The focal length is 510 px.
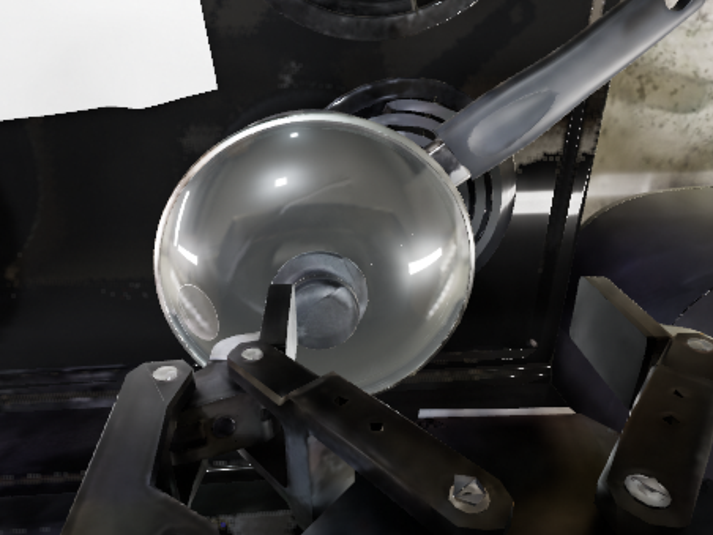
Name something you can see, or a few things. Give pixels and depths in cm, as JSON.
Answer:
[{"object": "pot", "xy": [474, 153], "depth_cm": 29.9}]

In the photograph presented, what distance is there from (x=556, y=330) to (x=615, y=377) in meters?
0.34

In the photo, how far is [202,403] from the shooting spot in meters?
0.10

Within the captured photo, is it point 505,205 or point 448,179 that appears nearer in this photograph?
point 448,179

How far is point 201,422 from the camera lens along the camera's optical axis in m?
0.11

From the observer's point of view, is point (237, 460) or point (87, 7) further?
point (237, 460)

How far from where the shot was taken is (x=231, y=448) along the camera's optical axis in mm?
112

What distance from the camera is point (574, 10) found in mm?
361

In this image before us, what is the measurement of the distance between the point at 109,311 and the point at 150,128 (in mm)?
156

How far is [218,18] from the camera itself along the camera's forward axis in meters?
0.34

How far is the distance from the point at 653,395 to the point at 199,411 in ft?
0.29

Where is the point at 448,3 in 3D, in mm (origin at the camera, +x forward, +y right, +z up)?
(345, 60, 172)

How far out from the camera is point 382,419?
0.283 ft

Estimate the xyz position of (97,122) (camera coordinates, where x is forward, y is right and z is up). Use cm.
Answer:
(35.3, -18.2, 10.1)

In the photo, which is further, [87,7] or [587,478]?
[87,7]

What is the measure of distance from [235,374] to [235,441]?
1.6cm

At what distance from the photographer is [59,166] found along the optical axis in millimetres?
361

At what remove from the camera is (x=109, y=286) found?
402 millimetres
